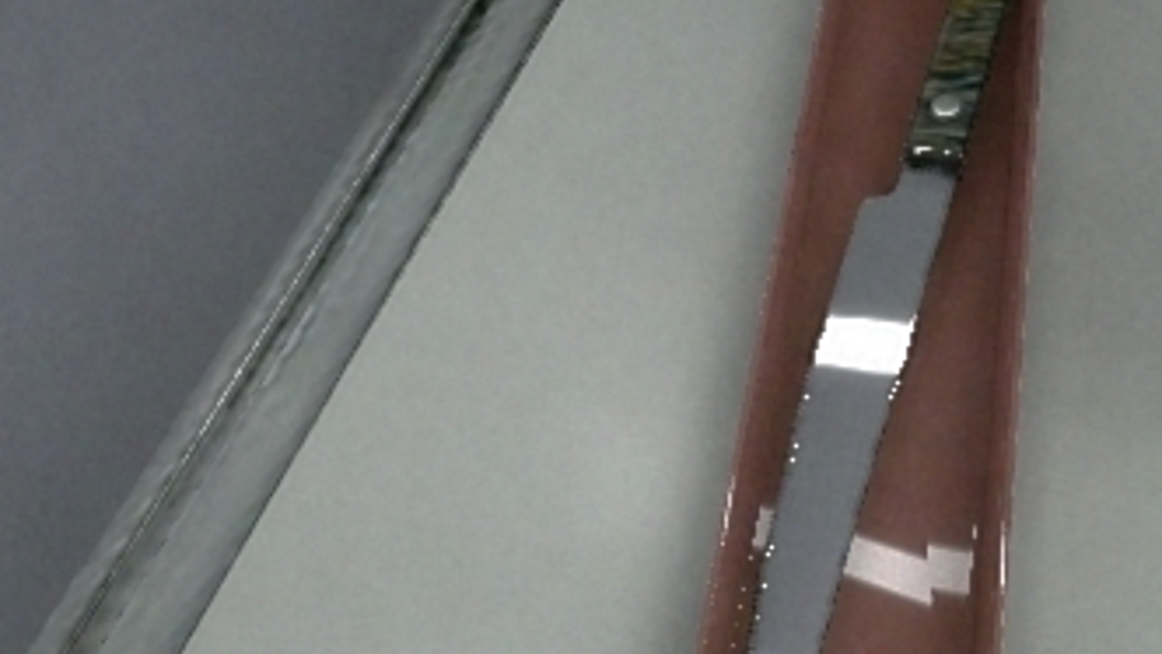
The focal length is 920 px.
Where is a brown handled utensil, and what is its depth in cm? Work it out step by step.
Position in the image: (869, 281)
Endpoints: (854, 227), (937, 252)
Span in the image = sqrt((937 - 854)^2 + (252 - 227)^2) = 87 px
Actual span ≈ 1.7 cm
Distance from the camera = focal length * actual span / span in the image = 920 * 1.7 / 87 = 18.0 cm
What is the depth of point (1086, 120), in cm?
20.4
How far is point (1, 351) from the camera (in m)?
0.23
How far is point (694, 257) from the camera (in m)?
0.21
